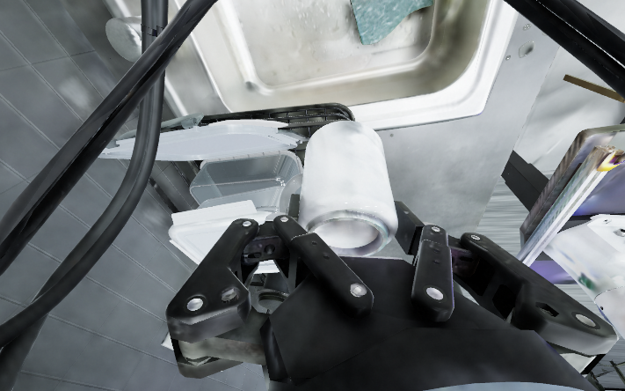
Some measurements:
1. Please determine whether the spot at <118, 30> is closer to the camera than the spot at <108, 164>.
Yes.
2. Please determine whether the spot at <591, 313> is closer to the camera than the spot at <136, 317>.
Yes.
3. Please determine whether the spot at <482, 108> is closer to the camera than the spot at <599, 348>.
No.
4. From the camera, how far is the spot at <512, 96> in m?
0.296
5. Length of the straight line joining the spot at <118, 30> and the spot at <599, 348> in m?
0.426
